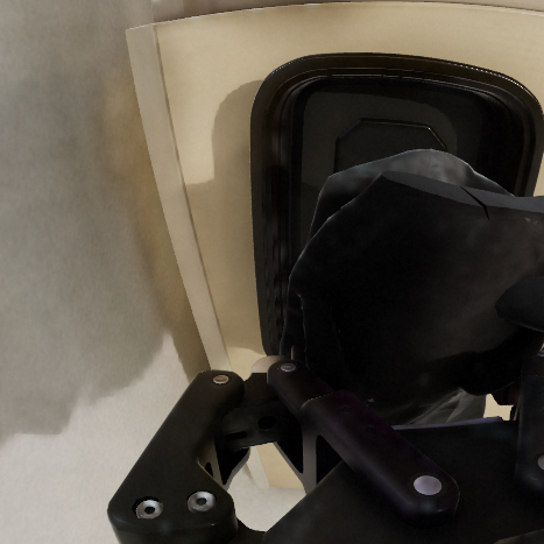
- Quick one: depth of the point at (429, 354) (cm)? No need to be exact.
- 11 centimeters.
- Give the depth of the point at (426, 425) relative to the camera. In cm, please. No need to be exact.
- 9 centimeters.
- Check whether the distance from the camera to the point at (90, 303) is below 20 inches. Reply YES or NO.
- YES.
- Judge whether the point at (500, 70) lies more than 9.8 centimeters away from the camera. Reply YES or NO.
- YES.
